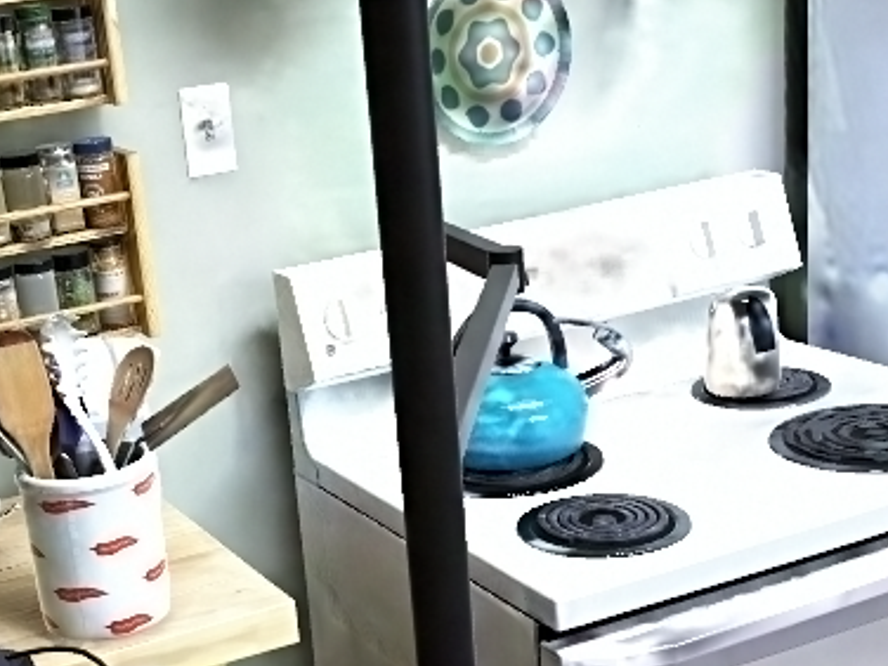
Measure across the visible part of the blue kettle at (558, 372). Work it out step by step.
Actual size ≈ 19.8 cm
Edges: (528, 467), (577, 318)
Size in the image = √((577 - 528)² + (467 - 318)²) = 157 px
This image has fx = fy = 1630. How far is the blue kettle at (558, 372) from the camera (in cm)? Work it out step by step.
Depth = focal length × actual size / size in the image = 1630 × 19.8 / 157 = 205.6 cm
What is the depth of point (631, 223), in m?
2.228
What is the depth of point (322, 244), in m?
2.212
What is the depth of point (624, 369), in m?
2.031
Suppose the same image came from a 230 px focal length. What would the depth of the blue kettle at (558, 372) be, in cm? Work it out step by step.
Depth = focal length × actual size / size in the image = 230 × 19.8 / 157 = 29.0 cm
